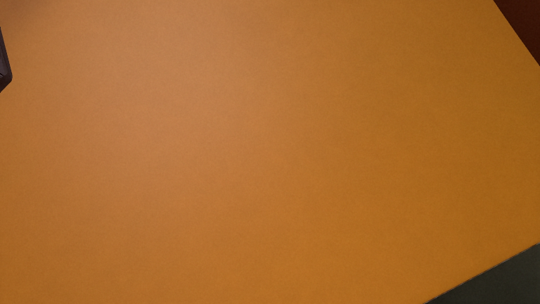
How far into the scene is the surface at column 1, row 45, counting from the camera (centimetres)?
About 9.3 cm.
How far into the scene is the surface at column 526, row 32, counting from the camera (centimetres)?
About 22.0 cm.
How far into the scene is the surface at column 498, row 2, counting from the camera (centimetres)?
About 22.7 cm.
